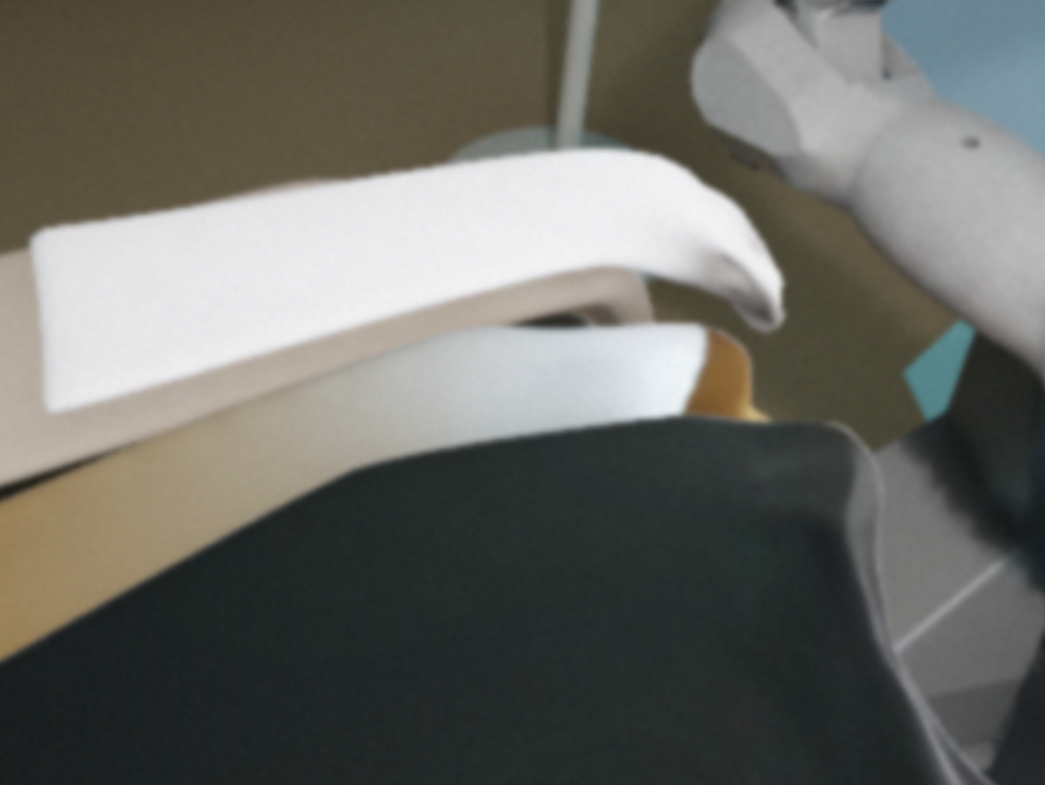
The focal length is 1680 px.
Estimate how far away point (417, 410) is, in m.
0.647
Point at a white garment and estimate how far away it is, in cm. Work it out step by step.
Pixel: (308, 252)
Endpoints: (39, 313), (754, 230)
Span in the image = √((754 − 39)² + (313 − 230)²) = 720 px
Physical span ≈ 30.7 cm
Distance from the camera = focal length × physical span ÷ span in the image = 1680 × 30.7 ÷ 720 = 71.6 cm
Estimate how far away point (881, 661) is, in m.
0.606
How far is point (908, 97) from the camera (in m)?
1.007
